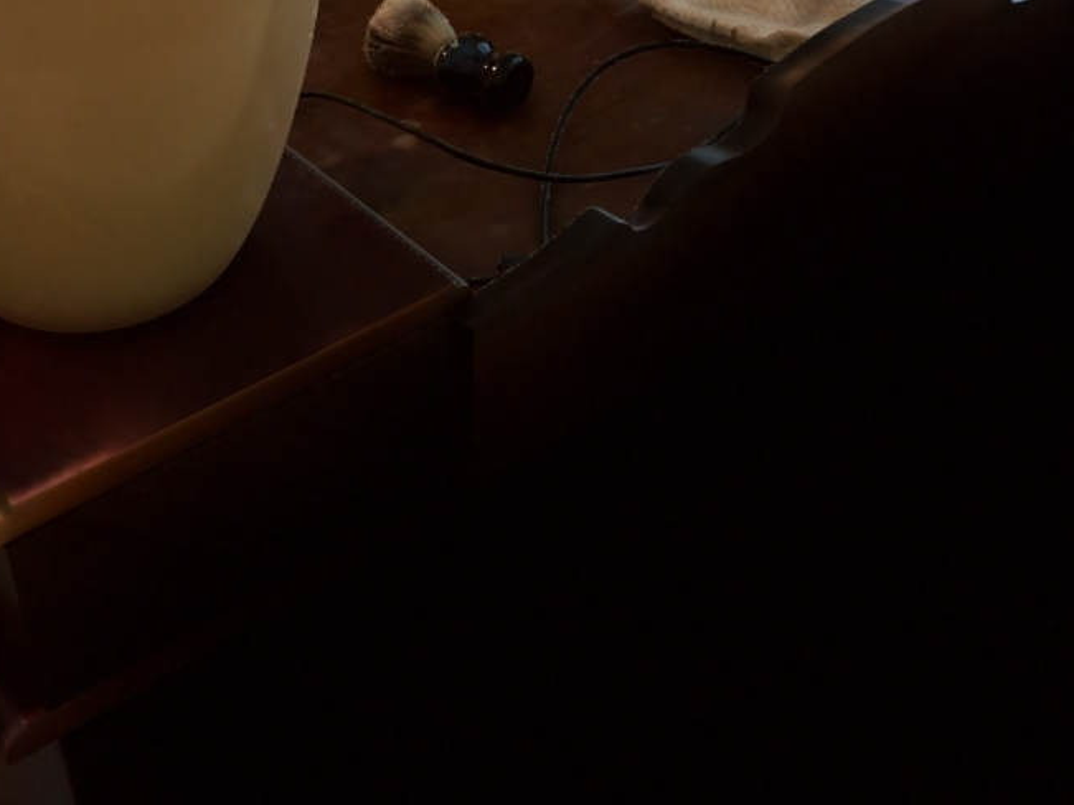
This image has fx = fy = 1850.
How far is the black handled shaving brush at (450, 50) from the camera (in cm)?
116.2
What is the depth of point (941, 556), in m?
1.294
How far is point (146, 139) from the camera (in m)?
0.698
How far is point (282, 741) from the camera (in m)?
0.935
